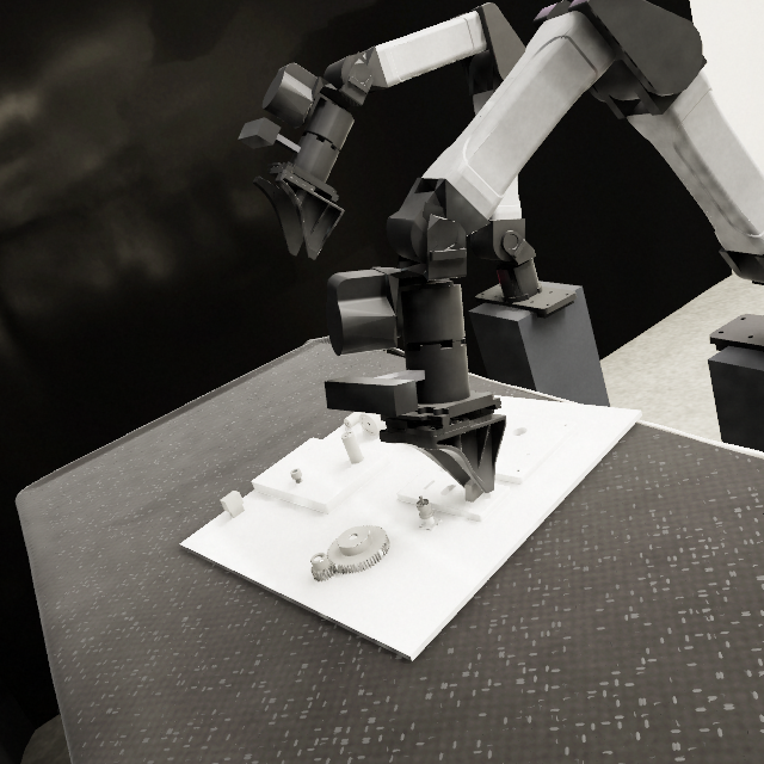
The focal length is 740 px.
For the large grey gear at x=361, y=547, the width is 58mm.
The z-distance from the camera to the large grey gear at x=361, y=547 is 703mm.
